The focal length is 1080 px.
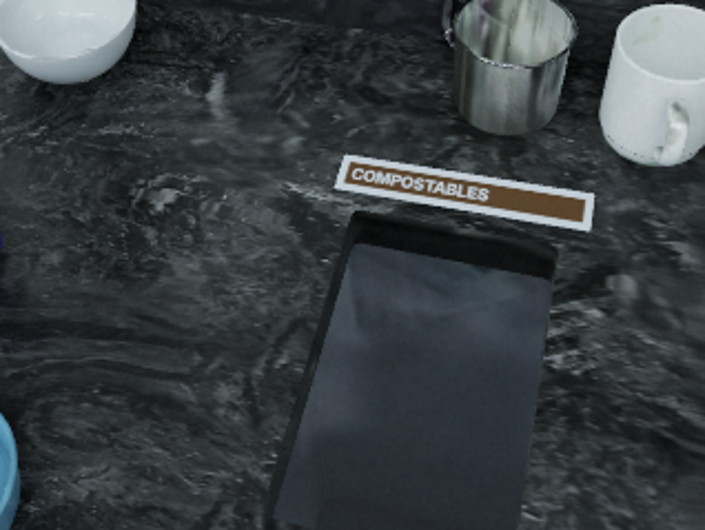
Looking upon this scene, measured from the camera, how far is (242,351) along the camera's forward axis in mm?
718

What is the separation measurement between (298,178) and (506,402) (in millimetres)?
468

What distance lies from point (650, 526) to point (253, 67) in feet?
1.473

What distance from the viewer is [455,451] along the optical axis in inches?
50.37

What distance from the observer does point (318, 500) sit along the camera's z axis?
4.654ft

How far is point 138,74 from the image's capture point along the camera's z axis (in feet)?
2.854

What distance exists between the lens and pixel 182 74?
869 mm

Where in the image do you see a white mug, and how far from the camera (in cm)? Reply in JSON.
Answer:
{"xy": [672, 67], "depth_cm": 81.7}

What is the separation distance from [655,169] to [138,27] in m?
0.431

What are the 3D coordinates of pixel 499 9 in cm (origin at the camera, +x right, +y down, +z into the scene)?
(11.0, -19.4, 82.1)

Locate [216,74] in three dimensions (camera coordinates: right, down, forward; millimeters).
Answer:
(-112, -156, 868)

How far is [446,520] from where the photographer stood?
1.416 metres

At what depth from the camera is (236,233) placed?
0.774 m

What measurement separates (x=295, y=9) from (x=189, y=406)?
0.368 meters

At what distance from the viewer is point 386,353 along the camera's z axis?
116.0 centimetres
